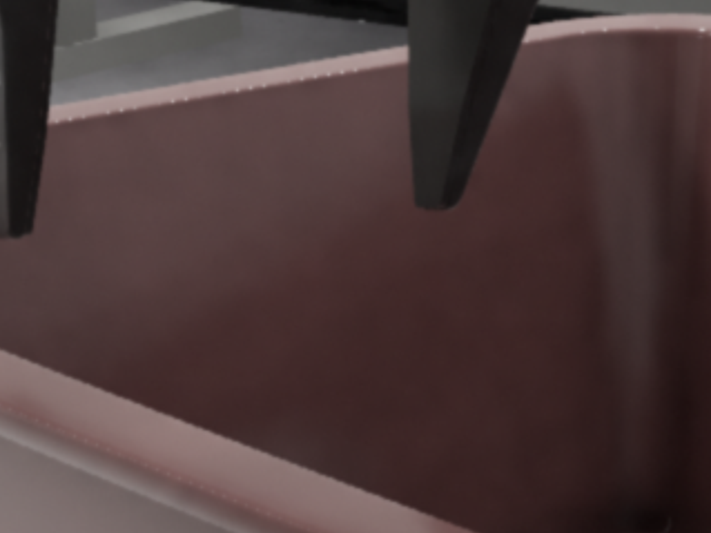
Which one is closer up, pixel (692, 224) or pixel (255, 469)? Pixel (255, 469).
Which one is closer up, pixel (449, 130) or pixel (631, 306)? Pixel (449, 130).
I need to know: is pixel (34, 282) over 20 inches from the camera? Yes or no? Yes.
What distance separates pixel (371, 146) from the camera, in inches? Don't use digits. Thirty-three inches.
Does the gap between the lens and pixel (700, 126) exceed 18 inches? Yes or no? Yes.
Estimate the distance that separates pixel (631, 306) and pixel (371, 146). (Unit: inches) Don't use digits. Two inches.
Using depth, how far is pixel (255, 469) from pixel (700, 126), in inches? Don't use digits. Eleven inches.
